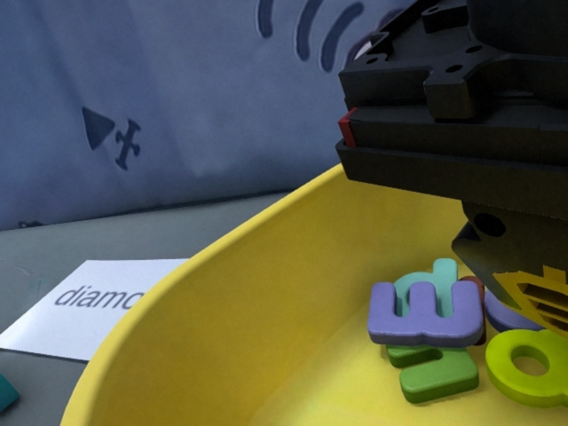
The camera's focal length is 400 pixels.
- estimated depth of pixel [538, 122]: 5.3cm
- camera depth of pixel [423, 50]: 8.1cm
- depth at pixel [269, 169]: 28.8cm
- Distance (pixel [558, 340], pixel [423, 50]): 9.6cm
